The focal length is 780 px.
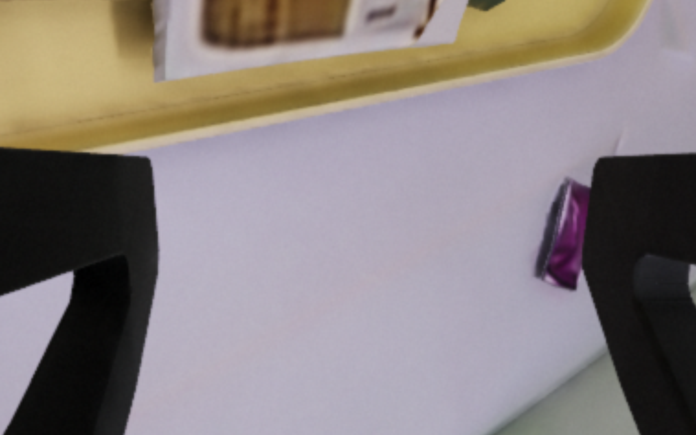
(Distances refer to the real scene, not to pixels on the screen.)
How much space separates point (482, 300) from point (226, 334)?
0.476ft

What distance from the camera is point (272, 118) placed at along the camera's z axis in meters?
0.280

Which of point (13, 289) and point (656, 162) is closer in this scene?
point (13, 289)

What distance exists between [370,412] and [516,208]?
12.6 centimetres

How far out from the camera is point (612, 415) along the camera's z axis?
17.63 inches

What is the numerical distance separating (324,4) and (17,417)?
21.3 centimetres

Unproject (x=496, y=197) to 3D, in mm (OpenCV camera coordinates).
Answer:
(73, -10, 393)

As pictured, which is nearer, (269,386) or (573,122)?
(269,386)

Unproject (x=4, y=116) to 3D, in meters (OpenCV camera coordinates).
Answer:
(-0.112, -0.033, 0.249)

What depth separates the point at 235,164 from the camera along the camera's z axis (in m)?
0.305

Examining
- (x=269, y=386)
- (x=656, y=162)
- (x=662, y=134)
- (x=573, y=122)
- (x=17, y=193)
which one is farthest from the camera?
(x=662, y=134)

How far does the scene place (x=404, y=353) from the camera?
1.289 feet

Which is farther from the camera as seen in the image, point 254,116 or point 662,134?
point 662,134

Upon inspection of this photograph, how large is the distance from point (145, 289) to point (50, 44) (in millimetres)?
189

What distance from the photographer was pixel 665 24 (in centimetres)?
42.1

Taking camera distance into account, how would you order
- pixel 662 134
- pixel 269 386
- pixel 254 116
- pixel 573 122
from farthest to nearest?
1. pixel 662 134
2. pixel 573 122
3. pixel 269 386
4. pixel 254 116

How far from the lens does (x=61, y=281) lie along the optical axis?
0.282 m

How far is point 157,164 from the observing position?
287 mm

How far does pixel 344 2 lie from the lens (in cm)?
26.7

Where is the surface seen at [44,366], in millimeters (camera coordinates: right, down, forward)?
(-29, 14, 74)

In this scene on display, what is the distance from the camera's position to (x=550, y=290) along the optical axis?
1.445 ft

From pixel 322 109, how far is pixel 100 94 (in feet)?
0.262

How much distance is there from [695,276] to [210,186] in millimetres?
354
